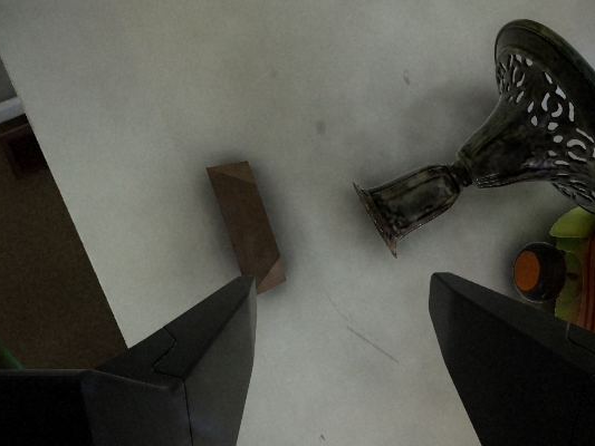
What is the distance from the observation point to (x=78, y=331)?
1244 mm

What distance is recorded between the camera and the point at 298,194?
0.23 metres

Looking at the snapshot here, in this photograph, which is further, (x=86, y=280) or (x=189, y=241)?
(x=86, y=280)

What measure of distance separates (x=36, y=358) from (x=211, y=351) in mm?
1408

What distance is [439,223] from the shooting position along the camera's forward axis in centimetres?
24.0

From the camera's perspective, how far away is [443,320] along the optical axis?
101 millimetres

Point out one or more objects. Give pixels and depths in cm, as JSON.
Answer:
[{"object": "dark metal candle holder", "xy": [522, 154], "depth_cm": 18.7}, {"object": "brown wooden block", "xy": [251, 225], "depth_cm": 20.7}]

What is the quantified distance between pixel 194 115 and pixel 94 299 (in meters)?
1.18

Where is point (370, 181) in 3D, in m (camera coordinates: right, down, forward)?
(0.037, -0.022, 0.236)

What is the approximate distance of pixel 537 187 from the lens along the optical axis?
0.24 m

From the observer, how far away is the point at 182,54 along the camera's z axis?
226 mm

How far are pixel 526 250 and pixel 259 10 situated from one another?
0.18 m

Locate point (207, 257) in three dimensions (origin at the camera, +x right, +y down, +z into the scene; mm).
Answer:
(-46, 17, 227)

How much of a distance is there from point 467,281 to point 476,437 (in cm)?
18.2

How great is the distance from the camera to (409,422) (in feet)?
0.78

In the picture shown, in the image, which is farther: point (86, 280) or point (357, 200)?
point (86, 280)

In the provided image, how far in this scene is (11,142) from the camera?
4.028 feet

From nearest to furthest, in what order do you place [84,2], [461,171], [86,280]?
[461,171]
[84,2]
[86,280]
